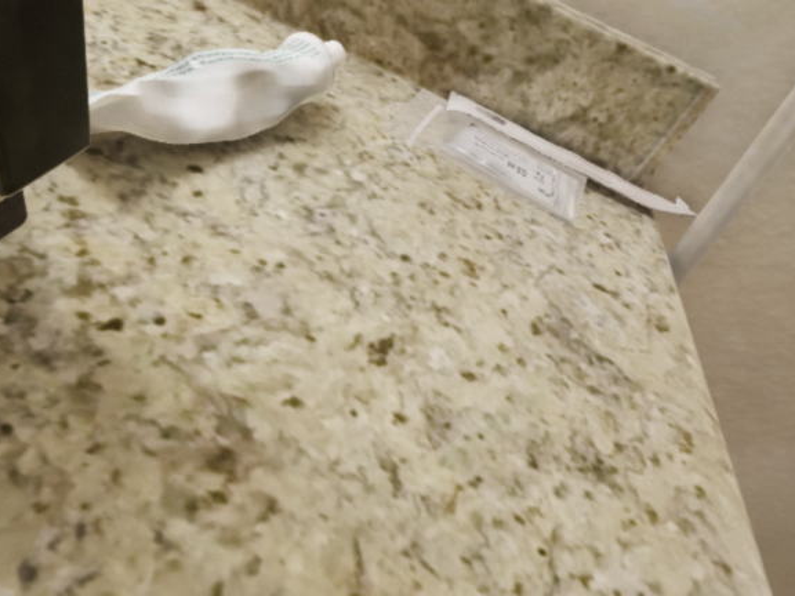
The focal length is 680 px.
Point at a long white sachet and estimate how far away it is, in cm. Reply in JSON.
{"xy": [458, 101], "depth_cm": 42.7}
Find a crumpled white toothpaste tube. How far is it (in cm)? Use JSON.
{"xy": [231, 97], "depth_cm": 29.5}
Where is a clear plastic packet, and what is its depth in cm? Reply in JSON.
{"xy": [442, 133], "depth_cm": 39.9}
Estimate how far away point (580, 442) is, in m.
0.25
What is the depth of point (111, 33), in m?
0.35
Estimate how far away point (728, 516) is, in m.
0.25
